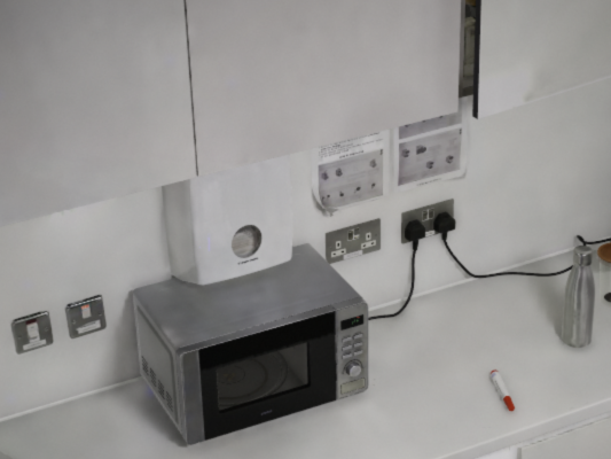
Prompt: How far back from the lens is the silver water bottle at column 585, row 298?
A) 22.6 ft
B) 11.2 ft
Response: B

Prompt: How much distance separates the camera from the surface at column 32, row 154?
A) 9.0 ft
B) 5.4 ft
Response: A

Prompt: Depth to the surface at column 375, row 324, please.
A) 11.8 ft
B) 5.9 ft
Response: A

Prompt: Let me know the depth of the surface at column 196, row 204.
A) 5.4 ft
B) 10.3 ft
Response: B

